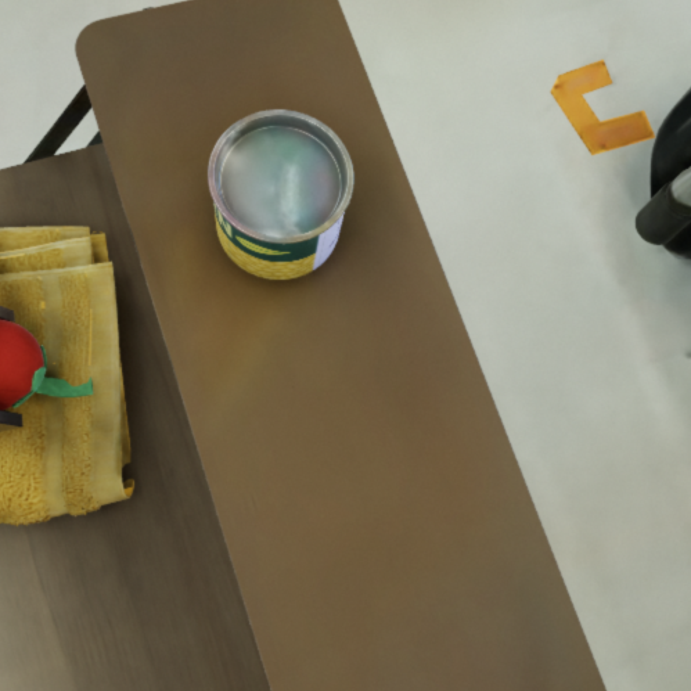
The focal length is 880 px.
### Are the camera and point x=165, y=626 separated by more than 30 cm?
Yes.

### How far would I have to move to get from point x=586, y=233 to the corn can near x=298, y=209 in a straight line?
Approximately 106.6 cm.

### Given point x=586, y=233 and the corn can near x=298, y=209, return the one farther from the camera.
Point x=586, y=233.

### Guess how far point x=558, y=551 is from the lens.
Approximately 125.8 cm.

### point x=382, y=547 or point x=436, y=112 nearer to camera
Point x=382, y=547.

